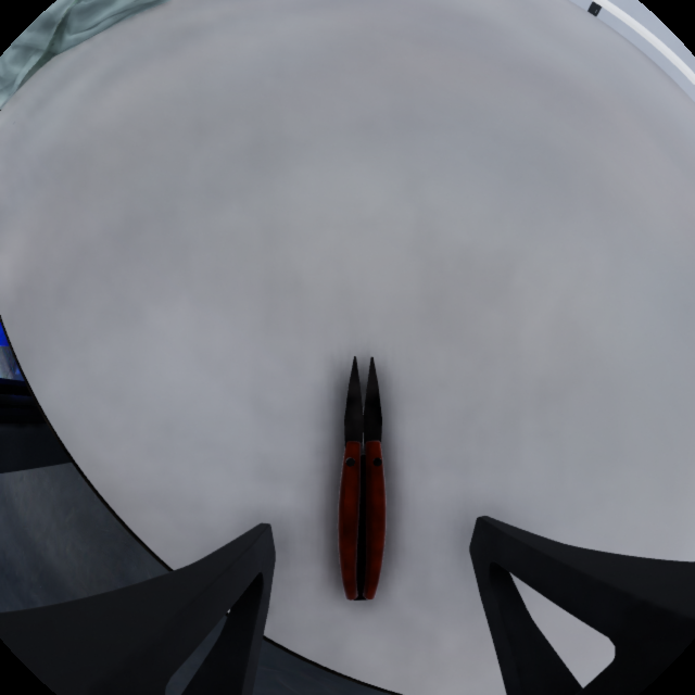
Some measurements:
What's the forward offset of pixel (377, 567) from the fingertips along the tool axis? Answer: Roughly 0.012 m ahead of the tips.
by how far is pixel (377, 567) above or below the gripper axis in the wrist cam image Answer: 0.025 m down.
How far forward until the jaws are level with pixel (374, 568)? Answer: Close to 0.012 m.
